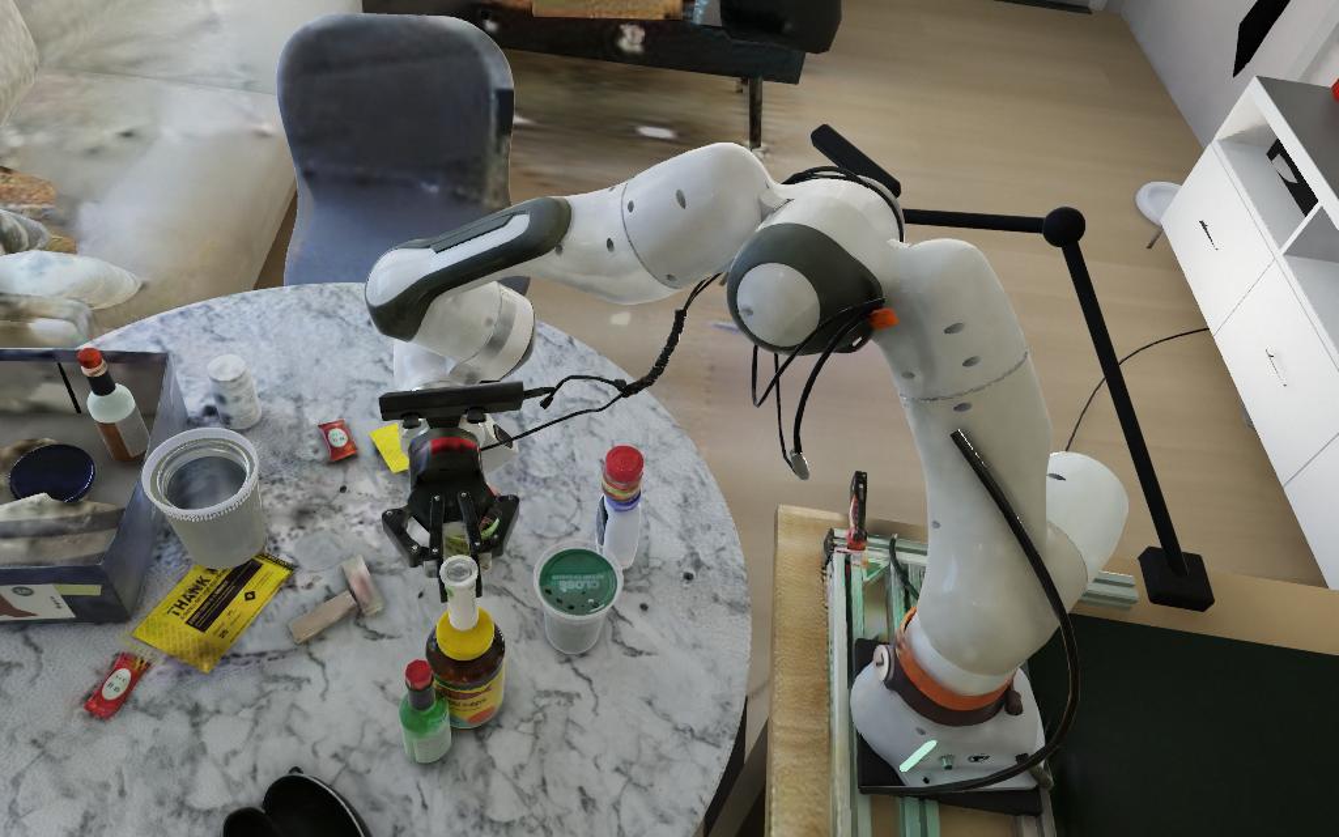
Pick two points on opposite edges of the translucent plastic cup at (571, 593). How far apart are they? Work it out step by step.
Actual span: about 9.2 cm
Opposite edges: (533, 573), (607, 612)
Apparent span = sqrt((607 - 533)^2 + (612 - 573)^2) = 84 px
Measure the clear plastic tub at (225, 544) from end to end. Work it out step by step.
Actual span: about 16.4 cm
Opposite edges: (174, 435), (258, 551)
Apparent span = sqrt((258 - 174)^2 + (551 - 435)^2) = 143 px
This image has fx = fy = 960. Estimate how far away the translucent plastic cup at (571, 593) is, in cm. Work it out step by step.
Distance = focal length * actual span / apparent span = 960 * 9.2 / 84 = 105.1 cm
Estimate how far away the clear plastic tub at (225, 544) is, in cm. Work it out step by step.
Distance = focal length * actual span / apparent span = 960 * 16.4 / 143 = 110.1 cm
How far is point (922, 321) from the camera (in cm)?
74.9
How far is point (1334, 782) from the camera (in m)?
1.17
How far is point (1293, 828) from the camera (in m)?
1.13
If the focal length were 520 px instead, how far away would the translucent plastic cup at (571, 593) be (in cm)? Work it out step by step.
Distance = focal length * actual span / apparent span = 520 * 9.2 / 84 = 57.0 cm
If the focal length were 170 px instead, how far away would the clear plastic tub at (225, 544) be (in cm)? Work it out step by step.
Distance = focal length * actual span / apparent span = 170 * 16.4 / 143 = 19.5 cm
